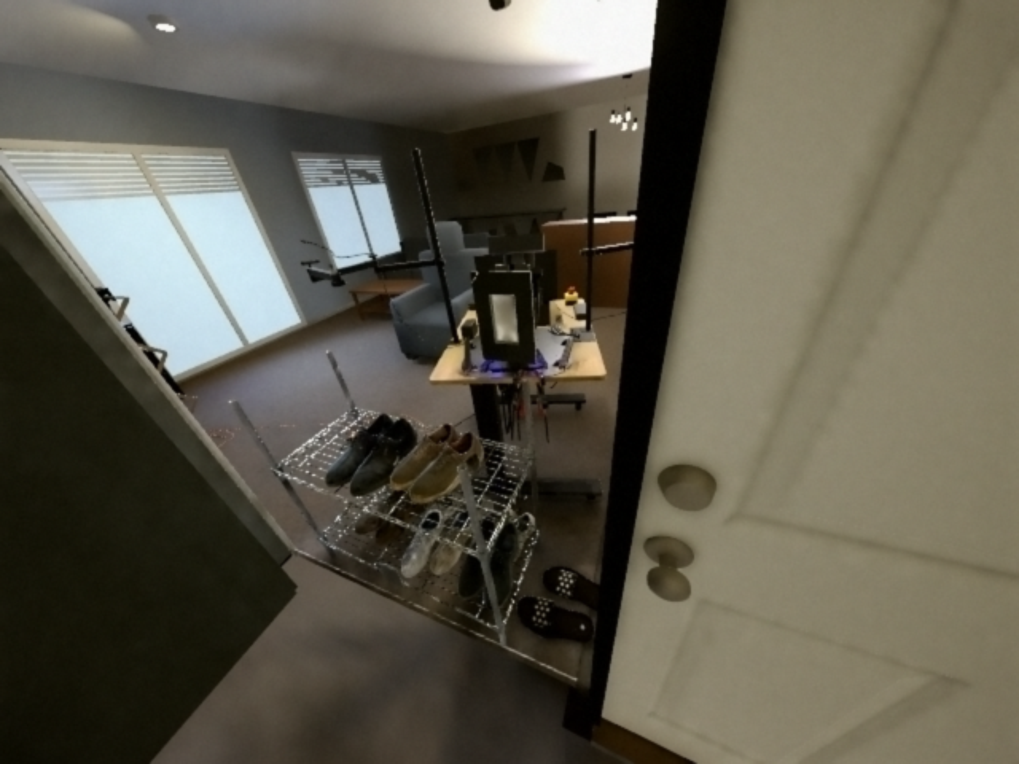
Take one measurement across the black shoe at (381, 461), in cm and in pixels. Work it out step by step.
Actual size ~ 29.6 cm
Edge pixels: (356, 496), (410, 424)
Apparent size = sqrt((410 - 356)**2 + (496 - 424)**2) = 90 px
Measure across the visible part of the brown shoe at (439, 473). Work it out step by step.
Actual size ~ 27.3 cm
Edge pixels: (410, 496), (480, 444)
Apparent size = sqrt((480 - 410)**2 + (496 - 444)**2) = 87 px
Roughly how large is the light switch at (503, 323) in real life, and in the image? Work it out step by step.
Actual size ~ 12.0 cm
Edge pixels: (500, 272), (506, 360)
Apparent size = sqrt((506 - 500)**2 + (360 - 272)**2) = 88 px
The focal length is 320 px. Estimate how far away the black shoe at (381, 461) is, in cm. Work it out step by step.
Distance = focal length * actual size / apparent size = 320 * 29.6 / 90 = 105.2 cm
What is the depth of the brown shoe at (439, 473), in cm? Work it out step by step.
Distance = focal length * actual size / apparent size = 320 * 27.3 / 87 = 100.4 cm
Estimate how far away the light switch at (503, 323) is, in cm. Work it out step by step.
Distance = focal length * actual size / apparent size = 320 * 12.0 / 88 = 43.6 cm
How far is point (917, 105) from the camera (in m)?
0.19
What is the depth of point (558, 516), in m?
1.56
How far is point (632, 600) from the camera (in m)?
0.56
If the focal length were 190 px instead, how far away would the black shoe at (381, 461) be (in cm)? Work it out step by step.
Distance = focal length * actual size / apparent size = 190 * 29.6 / 90 = 62.5 cm
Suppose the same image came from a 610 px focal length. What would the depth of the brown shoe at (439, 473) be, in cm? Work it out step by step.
Distance = focal length * actual size / apparent size = 610 * 27.3 / 87 = 191.4 cm
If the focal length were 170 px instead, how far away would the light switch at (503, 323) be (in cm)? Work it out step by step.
Distance = focal length * actual size / apparent size = 170 * 12.0 / 88 = 23.2 cm
